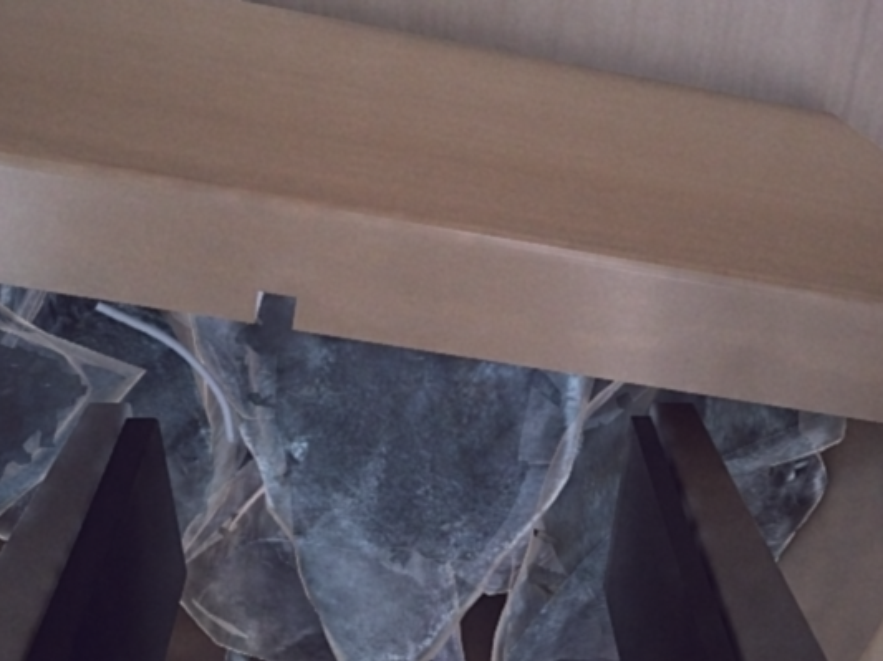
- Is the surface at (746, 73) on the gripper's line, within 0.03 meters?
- no
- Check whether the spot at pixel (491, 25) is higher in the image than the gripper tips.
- yes
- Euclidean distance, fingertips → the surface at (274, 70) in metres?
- 0.051 meters
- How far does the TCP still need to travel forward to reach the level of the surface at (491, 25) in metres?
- 0.071 meters
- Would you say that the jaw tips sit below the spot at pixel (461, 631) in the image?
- no
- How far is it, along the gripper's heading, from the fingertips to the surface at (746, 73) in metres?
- 0.071 meters
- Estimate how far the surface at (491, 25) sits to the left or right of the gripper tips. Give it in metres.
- 0.014 meters to the right
